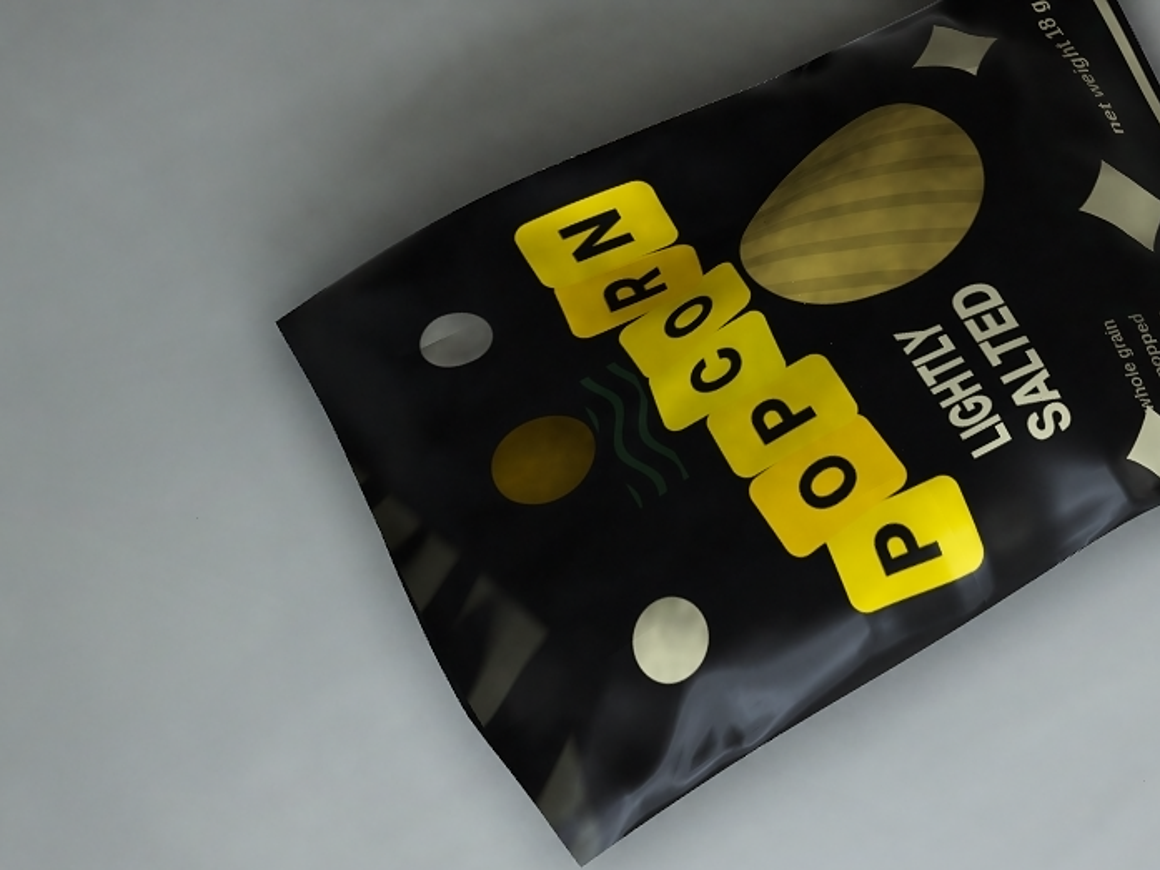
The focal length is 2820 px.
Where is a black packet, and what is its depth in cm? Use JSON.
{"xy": [1009, 333], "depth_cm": 48.7}
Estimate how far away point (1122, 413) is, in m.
0.487
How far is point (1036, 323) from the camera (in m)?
0.488
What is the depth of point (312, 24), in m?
0.558
